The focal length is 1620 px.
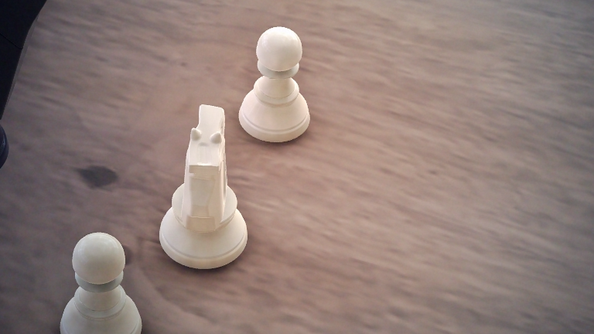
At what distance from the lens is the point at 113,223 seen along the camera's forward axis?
425mm

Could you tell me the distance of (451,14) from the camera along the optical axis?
1.620ft

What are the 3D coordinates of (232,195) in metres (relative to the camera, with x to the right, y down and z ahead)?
(-0.017, 0.007, 0.416)

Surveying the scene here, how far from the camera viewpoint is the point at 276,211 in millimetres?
432

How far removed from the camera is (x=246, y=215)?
430mm

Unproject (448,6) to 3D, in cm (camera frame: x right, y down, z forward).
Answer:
(4.6, -4.9, 49.6)

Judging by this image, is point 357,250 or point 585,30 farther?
point 585,30

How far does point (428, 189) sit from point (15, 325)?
0.118m

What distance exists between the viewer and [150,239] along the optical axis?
0.422m

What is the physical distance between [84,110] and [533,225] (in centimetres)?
12.8

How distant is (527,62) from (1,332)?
0.585ft

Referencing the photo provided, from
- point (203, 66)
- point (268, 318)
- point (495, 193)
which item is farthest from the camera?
point (203, 66)

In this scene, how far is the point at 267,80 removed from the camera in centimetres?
44.3

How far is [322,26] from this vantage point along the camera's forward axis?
0.486 meters

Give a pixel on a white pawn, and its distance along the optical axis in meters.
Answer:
[264, 120], 0.447 meters

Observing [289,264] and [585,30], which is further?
[585,30]

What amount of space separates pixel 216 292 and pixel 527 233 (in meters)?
0.086

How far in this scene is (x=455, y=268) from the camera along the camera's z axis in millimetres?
422
